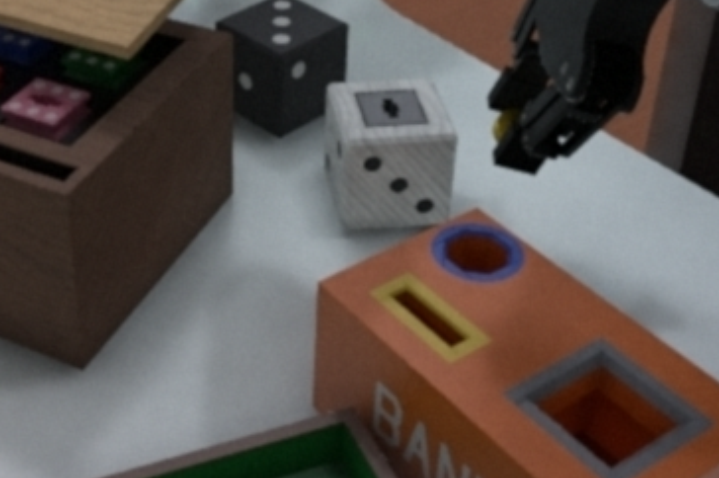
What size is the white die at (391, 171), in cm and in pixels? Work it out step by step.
Real size ≈ 6.4 cm
Edge pixels: (391, 81), (391, 227)
Size in the image = 227 - 81 = 146 px
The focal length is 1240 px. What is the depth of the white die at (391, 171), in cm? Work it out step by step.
Distance from the camera = focal length · real size / size in the image = 1240 · 6.4 / 146 = 54.4 cm
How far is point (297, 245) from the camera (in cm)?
53.3
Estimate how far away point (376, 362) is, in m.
0.405
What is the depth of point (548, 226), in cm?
54.1
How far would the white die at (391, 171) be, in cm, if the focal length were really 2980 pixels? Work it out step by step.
Distance from the camera = focal length · real size / size in the image = 2980 · 6.4 / 146 = 130.6 cm
